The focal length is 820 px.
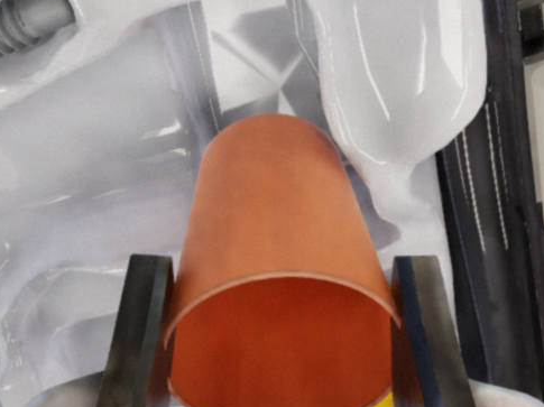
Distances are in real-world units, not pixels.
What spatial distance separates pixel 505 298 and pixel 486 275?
1.0 centimetres

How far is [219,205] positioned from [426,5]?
0.050m

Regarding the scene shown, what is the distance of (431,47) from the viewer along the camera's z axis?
145mm

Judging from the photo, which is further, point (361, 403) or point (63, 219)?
point (63, 219)

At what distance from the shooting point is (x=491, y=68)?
17.8 centimetres

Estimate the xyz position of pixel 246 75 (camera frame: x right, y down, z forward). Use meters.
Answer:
(-0.006, -0.030, 0.190)

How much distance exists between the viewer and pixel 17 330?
0.207m

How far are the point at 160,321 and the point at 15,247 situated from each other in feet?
0.298

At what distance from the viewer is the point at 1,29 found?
0.147 m

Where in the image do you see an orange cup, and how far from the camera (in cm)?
(266, 253), 12.6 cm

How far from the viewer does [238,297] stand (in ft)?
0.548

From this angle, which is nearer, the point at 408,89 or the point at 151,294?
the point at 151,294

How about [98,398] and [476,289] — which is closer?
[98,398]

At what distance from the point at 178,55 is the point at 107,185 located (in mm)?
37

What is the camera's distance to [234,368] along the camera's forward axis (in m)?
0.155

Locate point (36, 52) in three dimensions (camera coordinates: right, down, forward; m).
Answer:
(-0.046, -0.029, 0.159)

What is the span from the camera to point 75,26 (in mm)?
151

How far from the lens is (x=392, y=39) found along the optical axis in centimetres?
14.4
